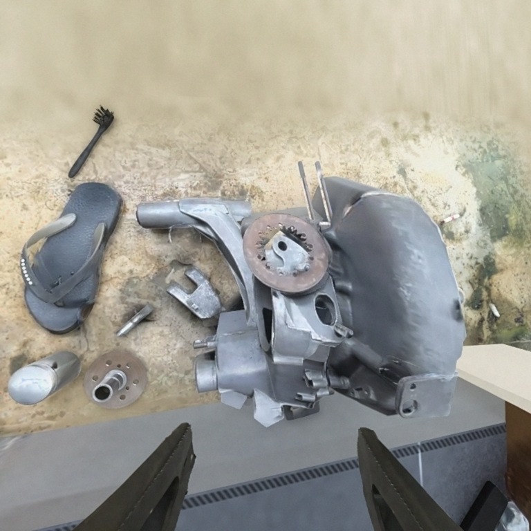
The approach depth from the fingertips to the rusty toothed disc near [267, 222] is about 206 mm.
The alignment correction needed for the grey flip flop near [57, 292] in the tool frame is 350 mm left and 40 mm down.
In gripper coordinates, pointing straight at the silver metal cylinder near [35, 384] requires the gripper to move down.
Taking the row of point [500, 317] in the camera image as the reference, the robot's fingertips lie below it.
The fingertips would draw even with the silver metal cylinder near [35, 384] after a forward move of 181 mm.
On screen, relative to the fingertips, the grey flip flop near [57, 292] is higher.
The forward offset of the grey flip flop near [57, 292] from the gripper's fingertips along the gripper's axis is 236 mm.
